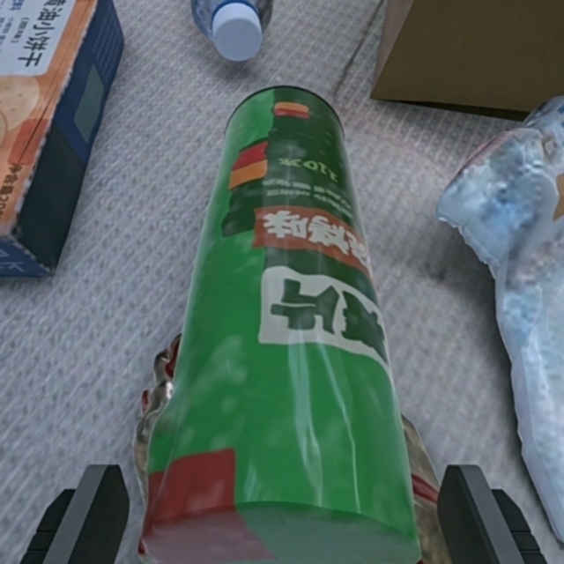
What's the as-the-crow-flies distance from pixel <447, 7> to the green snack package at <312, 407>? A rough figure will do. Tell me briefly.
That's roughly 25cm.

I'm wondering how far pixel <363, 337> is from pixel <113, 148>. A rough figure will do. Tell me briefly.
Around 24cm.

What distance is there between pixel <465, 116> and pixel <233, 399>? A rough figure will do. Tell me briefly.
Just about 28cm.

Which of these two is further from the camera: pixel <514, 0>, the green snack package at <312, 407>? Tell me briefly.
Pixel <514, 0>, I'd say.

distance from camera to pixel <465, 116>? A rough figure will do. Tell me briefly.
It's about 30cm away.

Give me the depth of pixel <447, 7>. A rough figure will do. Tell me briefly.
Close to 24cm.

